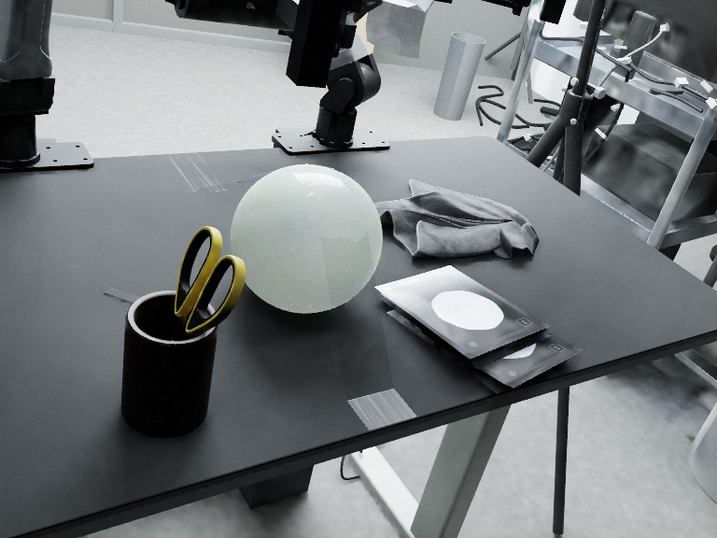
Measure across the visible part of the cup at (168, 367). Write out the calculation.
Physical size ≈ 13.0 cm
Endpoints: (165, 437), (173, 290)
Size in the image = √((173 − 165)² + (437 − 290)²) = 147 px
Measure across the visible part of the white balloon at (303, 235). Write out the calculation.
Physical size ≈ 16.1 cm
Endpoints: (247, 285), (361, 186)
Size in the image = √((361 − 247)² + (285 − 186)²) = 151 px
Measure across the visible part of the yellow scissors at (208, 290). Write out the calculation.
Physical size ≈ 8.6 cm
Endpoints: (200, 334), (220, 234)
Size in the image = √((220 − 200)² + (334 − 234)²) = 102 px
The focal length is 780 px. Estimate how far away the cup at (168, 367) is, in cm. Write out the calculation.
Distance from the camera = focal length × physical size ÷ size in the image = 780 × 13.0 ÷ 147 = 69.0 cm
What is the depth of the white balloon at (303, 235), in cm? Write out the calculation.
Distance from the camera = focal length × physical size ÷ size in the image = 780 × 16.1 ÷ 151 = 83.2 cm
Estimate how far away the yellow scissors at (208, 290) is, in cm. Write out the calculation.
Distance from the camera = focal length × physical size ÷ size in the image = 780 × 8.6 ÷ 102 = 65.8 cm
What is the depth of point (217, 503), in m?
1.65
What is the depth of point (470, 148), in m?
1.41
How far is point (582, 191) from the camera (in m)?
2.29
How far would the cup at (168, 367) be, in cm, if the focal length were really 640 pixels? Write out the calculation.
Distance from the camera = focal length × physical size ÷ size in the image = 640 × 13.0 ÷ 147 = 56.6 cm
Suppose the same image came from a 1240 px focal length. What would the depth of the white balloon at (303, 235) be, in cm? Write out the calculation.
Distance from the camera = focal length × physical size ÷ size in the image = 1240 × 16.1 ÷ 151 = 132.2 cm
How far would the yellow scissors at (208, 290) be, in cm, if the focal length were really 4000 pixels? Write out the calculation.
Distance from the camera = focal length × physical size ÷ size in the image = 4000 × 8.6 ÷ 102 = 337.3 cm
